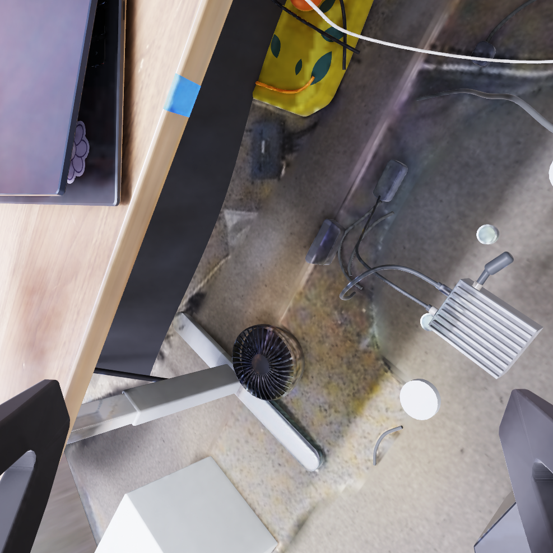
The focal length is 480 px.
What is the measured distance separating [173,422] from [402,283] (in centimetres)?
98.4

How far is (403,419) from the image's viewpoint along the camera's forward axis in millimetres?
1135

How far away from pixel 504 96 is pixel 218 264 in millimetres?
982

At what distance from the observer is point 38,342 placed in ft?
1.32

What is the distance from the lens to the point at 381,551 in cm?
118.6

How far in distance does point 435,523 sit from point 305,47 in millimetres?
1161

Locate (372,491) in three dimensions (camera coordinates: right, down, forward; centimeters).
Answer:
(23.8, 52.9, 119.4)

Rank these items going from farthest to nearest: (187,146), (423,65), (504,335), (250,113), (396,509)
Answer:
1. (250,113)
2. (187,146)
3. (396,509)
4. (423,65)
5. (504,335)

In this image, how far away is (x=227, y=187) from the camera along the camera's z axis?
1.44 m

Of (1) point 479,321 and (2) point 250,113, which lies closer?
(1) point 479,321

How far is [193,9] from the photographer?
0.884 feet

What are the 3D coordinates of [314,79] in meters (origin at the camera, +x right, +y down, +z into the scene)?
(0.091, -0.476, 1.170)

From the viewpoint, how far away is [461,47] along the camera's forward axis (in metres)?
1.02

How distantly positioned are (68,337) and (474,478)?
965 mm

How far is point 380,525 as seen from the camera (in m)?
1.19

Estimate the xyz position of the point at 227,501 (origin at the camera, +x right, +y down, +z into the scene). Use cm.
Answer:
(-14.4, 66.6, 143.7)

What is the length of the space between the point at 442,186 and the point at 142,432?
4.501 feet

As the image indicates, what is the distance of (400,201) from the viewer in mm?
1117

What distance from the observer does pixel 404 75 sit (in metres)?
1.10

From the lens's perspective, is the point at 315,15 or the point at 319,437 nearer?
the point at 315,15

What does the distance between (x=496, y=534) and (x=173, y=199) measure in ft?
3.50

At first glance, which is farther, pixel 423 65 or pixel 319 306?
pixel 319 306

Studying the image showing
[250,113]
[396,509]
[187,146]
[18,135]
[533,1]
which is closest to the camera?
[18,135]
